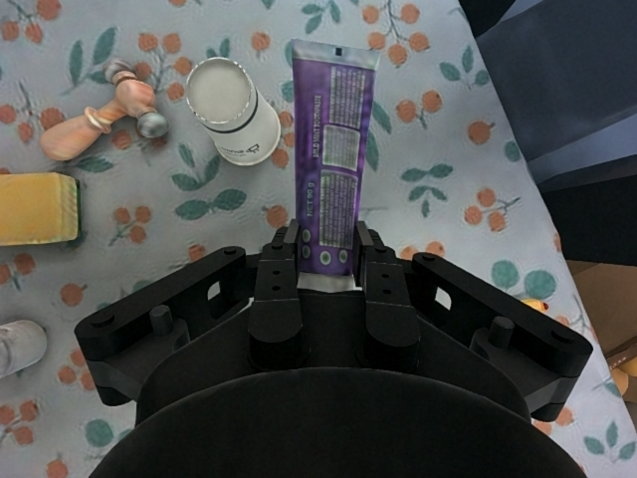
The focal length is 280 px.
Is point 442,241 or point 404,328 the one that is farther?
point 442,241

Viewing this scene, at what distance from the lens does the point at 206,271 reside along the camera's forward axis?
0.323ft

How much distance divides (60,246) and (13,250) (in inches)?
2.05

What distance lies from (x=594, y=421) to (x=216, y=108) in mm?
500

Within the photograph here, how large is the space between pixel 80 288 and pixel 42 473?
0.211m

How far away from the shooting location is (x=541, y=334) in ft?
0.240

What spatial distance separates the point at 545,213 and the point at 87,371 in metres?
0.535

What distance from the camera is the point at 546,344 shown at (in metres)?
0.070

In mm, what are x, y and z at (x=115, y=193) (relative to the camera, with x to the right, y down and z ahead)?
(-223, -50, 309)

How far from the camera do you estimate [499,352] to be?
77mm

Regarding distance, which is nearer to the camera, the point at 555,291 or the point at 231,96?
the point at 231,96

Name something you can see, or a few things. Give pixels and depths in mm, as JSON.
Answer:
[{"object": "light orange toy hammer", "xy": [61, 146], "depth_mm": 281}, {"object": "white paper cup", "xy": [241, 119], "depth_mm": 227}, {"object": "small white jar", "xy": [20, 345], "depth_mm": 282}, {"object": "purple tube", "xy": [321, 159], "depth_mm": 144}]

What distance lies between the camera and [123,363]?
0.230 feet

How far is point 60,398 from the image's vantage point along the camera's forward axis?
12.25 inches

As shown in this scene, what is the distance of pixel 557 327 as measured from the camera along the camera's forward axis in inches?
2.90

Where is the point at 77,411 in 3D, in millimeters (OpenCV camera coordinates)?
(-268, 192, 311)

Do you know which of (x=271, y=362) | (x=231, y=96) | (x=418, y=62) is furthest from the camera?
(x=418, y=62)

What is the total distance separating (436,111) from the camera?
30.6 cm
